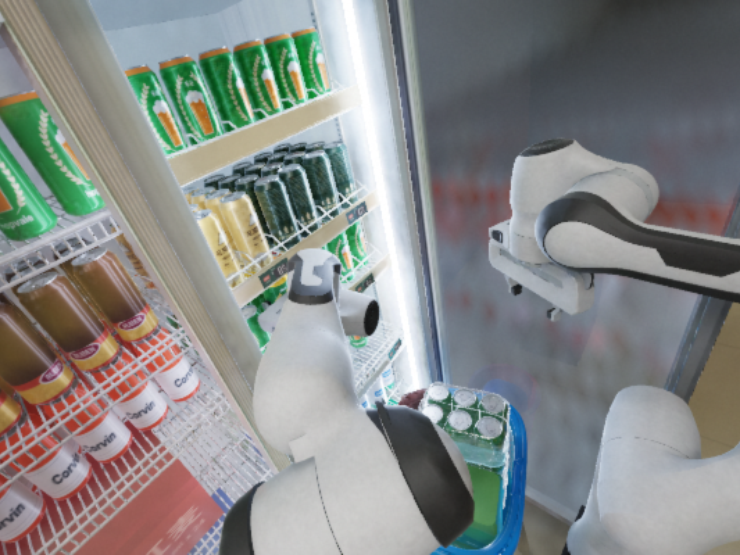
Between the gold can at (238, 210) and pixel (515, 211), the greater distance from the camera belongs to the gold can at (238, 210).
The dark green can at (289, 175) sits 787 mm from the camera.
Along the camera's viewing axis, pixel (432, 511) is 264 mm out.
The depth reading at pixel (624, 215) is 435 mm.
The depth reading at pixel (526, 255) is 606 mm.
